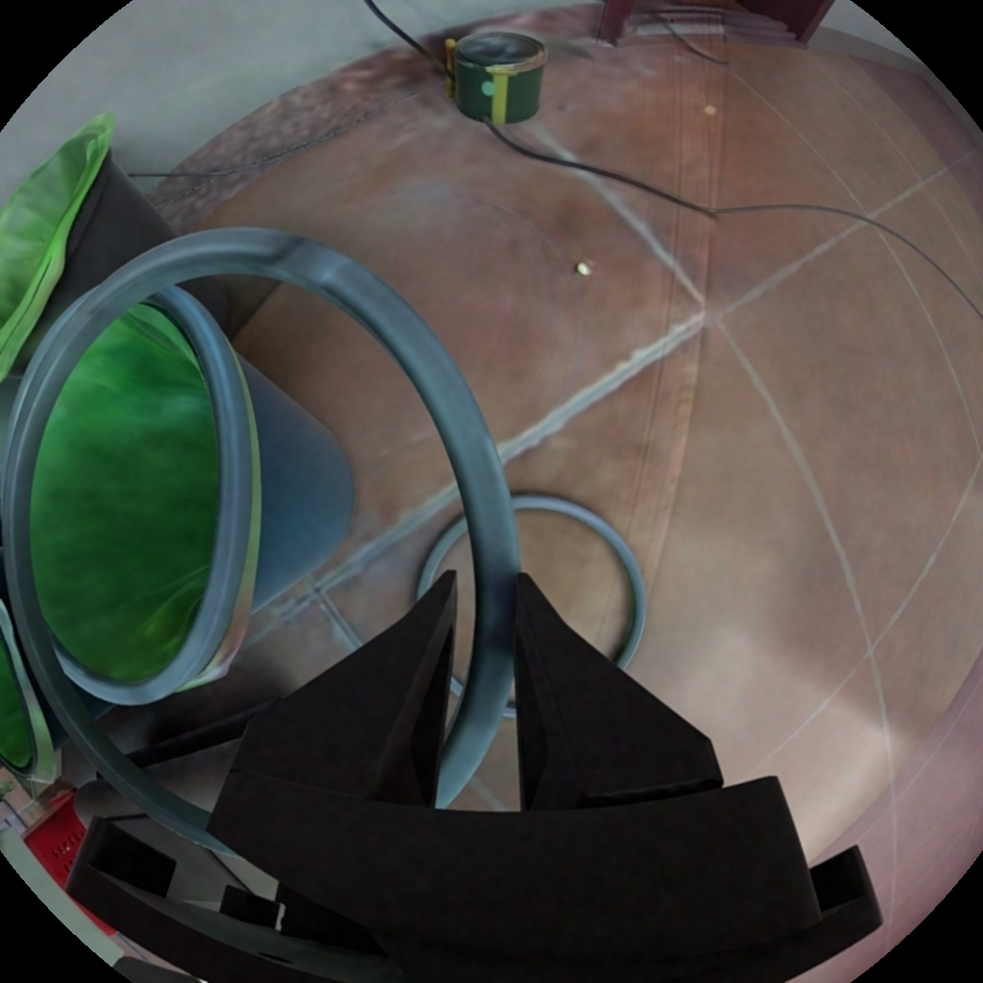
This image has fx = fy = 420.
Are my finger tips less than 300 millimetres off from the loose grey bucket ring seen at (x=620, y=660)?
no

